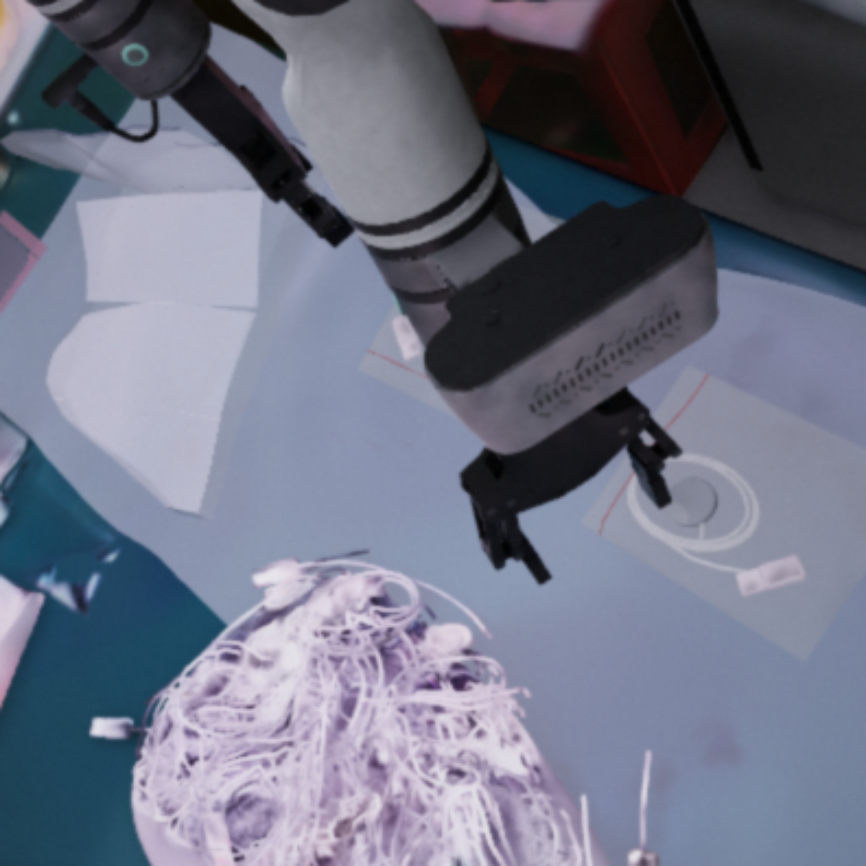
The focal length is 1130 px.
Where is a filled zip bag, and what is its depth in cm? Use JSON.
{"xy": [762, 506], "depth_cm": 62.0}
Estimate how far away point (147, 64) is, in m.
0.569
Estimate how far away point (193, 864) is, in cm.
71.9
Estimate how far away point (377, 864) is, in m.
0.566
